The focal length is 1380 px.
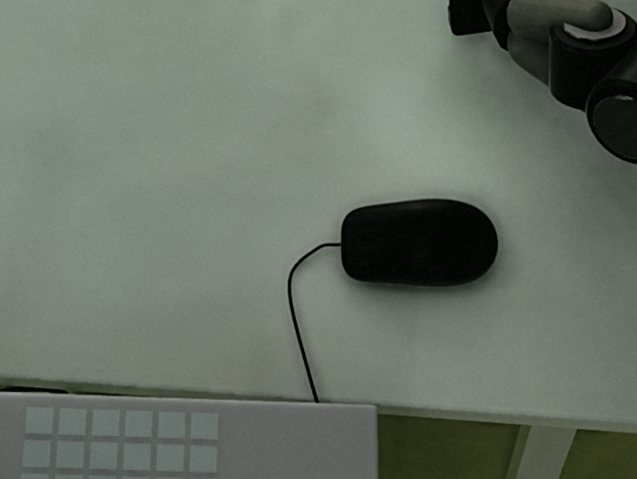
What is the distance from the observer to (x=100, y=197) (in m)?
1.02

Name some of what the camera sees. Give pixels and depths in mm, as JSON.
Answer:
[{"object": "black computer mouse", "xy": [403, 235], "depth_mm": 971}]

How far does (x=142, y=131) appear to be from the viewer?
1043 mm

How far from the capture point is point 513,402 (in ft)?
3.16

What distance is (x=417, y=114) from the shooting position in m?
1.04

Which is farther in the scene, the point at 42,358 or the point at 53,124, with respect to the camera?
the point at 53,124

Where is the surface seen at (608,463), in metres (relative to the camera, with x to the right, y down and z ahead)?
(0.348, 0.268, 1.681)

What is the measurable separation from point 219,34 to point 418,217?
22.7cm

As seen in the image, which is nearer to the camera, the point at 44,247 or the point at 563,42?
the point at 563,42

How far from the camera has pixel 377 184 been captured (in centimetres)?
102.2

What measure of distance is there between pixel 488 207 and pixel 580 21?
0.549 ft

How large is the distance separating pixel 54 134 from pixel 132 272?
5.07 inches

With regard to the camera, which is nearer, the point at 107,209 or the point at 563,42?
the point at 563,42

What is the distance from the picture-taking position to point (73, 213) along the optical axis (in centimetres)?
102.2

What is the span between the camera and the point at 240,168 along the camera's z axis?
1030 mm

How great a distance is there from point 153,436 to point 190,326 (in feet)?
0.71

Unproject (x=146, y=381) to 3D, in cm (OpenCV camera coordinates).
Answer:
(-12.2, 10.0, 97.6)

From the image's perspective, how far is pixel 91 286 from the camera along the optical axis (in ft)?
3.29
